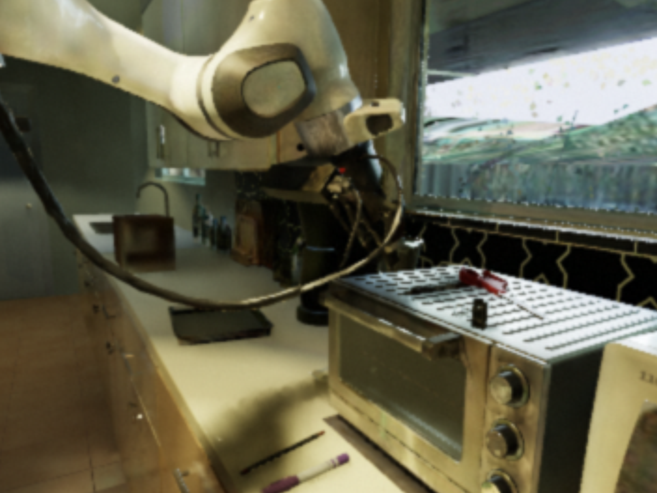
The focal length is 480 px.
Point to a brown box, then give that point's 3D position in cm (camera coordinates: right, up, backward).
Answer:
(157,236), at (-70.4, 4.0, -207.7)

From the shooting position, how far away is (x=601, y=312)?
2.064ft

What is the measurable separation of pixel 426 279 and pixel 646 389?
48.6 cm

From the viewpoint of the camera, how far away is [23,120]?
104.8cm

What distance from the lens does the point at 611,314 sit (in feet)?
2.04

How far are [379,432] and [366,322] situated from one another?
7.77 inches

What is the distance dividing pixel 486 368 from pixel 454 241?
686 mm

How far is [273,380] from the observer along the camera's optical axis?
3.339 feet

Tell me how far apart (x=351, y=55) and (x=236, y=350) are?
2.834 feet

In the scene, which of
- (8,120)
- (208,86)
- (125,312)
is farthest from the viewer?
(125,312)

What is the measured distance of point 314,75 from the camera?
535 mm

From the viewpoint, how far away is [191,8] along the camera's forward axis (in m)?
1.91

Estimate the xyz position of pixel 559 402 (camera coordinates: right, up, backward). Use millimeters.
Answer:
(239, -162, -481)

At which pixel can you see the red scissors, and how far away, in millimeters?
(471, 277), 734 millimeters

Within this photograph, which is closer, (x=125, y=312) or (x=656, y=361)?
(x=656, y=361)

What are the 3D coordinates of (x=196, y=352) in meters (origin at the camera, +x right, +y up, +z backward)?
(-0.311, -0.253, -1.178)

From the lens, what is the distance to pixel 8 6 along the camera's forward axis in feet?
1.28

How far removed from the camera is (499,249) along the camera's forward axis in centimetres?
105.1

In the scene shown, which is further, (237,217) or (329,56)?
(237,217)
